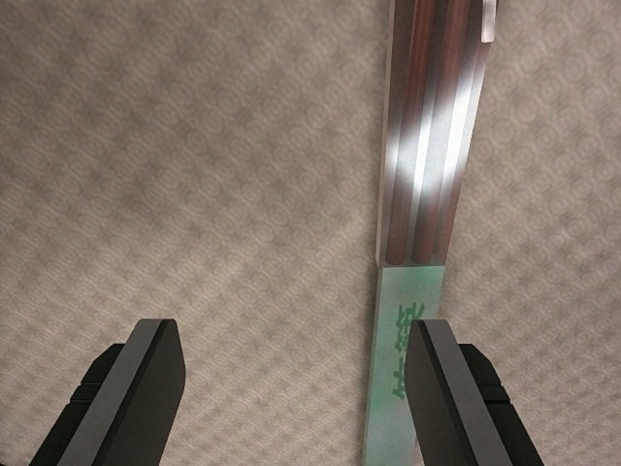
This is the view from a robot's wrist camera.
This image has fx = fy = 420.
- The spot at pixel (71, 463) or the spot at pixel (414, 286), which one's closer?
- the spot at pixel (71, 463)
- Give the depth of the spot at pixel (55, 433) relative to the camera. Measure in cm. A rough figure will do. Write numbers in words.
- seven centimetres
- So how far away from us is the spot at pixel (71, 436) in this picture, in cm? A rough figure will do. Write numbers in words.
- seven centimetres
- What is the depth value of the spot at pixel (464, 366), in cm? A rough figure will do. Write numbers in words.
- eight centimetres
- How far do you reckon the spot at pixel (414, 286) is from the spot at pixel (464, 366), in cm? A rough figure will do. Write numbers in words.
- seven centimetres
